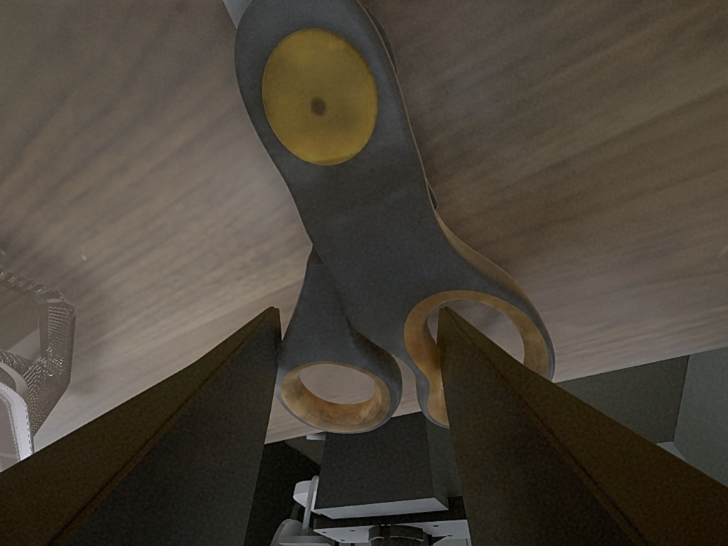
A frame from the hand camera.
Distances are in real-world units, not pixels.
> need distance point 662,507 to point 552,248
8 cm.
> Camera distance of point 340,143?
4 cm.
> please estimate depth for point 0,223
10 cm.
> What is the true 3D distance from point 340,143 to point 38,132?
10 cm.
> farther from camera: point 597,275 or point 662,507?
Point 597,275.
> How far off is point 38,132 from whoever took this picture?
8 cm.
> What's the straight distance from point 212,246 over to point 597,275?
14 cm.
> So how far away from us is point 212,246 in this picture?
10 cm.
